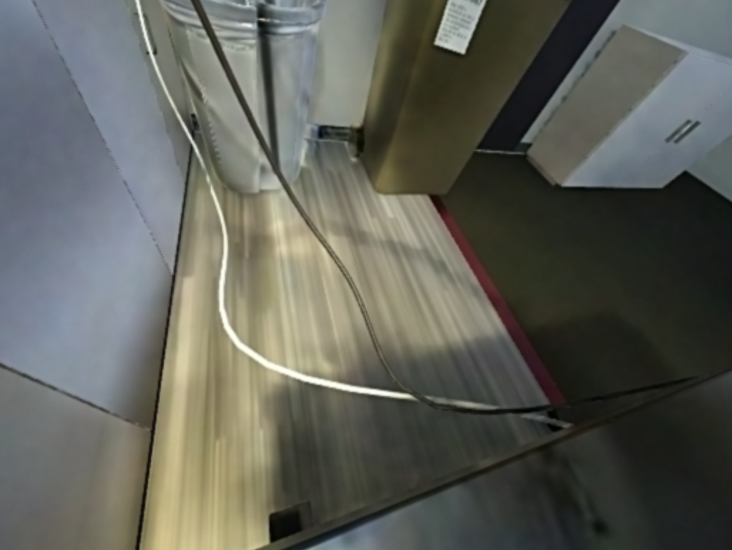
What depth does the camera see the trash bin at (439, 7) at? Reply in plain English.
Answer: Close to 87.3 cm.
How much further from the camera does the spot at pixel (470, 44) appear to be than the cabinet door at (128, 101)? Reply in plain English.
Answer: Close to 29.5 cm.
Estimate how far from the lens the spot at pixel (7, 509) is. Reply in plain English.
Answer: About 34.0 cm from the camera.
